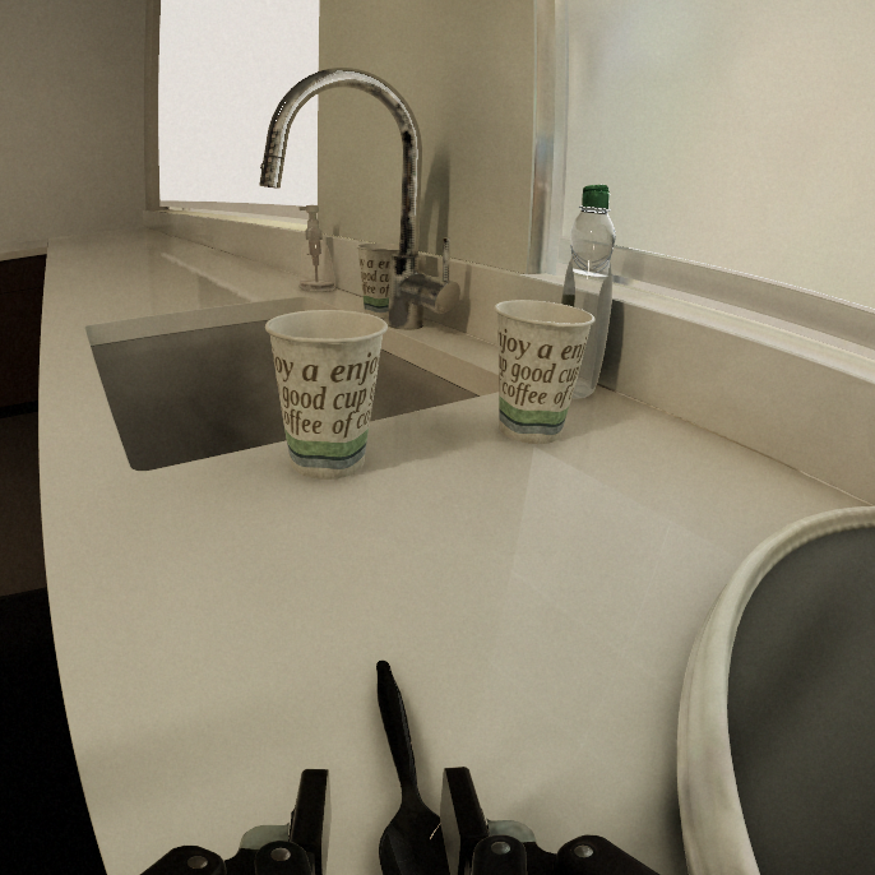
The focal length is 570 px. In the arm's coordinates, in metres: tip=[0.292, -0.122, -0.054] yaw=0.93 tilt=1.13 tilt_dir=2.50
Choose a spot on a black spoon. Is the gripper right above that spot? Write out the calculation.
Black spoon: pixel (403, 869)
Spot straight below the gripper: (380, 844)
Error right in the image ≈ 0.008 m
Error up in the image ≈ -0.008 m
Image right, in the arm's axes = (cos(yaw), sin(yaw)) = (cos(0.93), sin(0.93)) = (0.598, 0.802)
Image up, in the arm's axes = (-sin(yaw), cos(yaw)) = (-0.802, 0.598)
Move = error right · image right + error up · image up = 0.008 · (0.598, 0.802) + (-0.008) · (-0.802, 0.598) = (0.011, 0.002) m
New position = tip + move = (0.292, -0.122) + (0.011, 0.002) = (0.303, -0.120) m
Length of the move = √(0.011² + 0.002²) = 0.011 m
Lined up (within 0.02 m)? 0.011 < 0.02, so yes
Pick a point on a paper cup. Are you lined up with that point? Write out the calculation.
Paper cup: pixel (327, 398)
Spot straight below the gripper: (380, 844)
Error right in the image ≈ -0.031 m
Error up in the image ≈ 0.276 m
Image right, in the arm's axes = (cos(yaw), sin(yaw)) = (cos(0.93), sin(0.93)) = (0.598, 0.802)
Image up, in the arm's axes = (-sin(yaw), cos(yaw)) = (-0.802, 0.598)
Move = error right · image right + error up · image up = -0.031 · (0.598, 0.802) + 0.276 · (-0.802, 0.598) = (-0.240, 0.140) m
New position = tip + move = (0.292, -0.122) + (-0.240, 0.140) = (0.052, 0.018) m
Length of the move = √((-0.240)² + 0.140²) = 0.278 m
Lined up (within 0.02 m)? 0.278 ≥ 0.02, so no
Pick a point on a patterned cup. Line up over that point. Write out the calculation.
Patterned cup: pixel (536, 345)
Spot straight below the gripper: (380, 844)
Error right in the image ≈ 0.134 m
Error up in the image ≈ 0.339 m
Image right, in the arm's axes = (cos(yaw), sin(yaw)) = (cos(0.93), sin(0.93)) = (0.598, 0.802)
Image up, in the arm's axes = (-sin(yaw), cos(yaw)) = (-0.802, 0.598)
Move = error right · image right + error up · image up = 0.134 · (0.598, 0.802) + 0.339 · (-0.802, 0.598) = (-0.192, 0.310) m
New position = tip + move = (0.292, -0.122) + (-0.192, 0.310) = (0.100, 0.188) m
Length of the move = √((-0.192)² + 0.310²) = 0.365 m
Lined up already (within 0.02 m)? 0.365 ≥ 0.02, so no
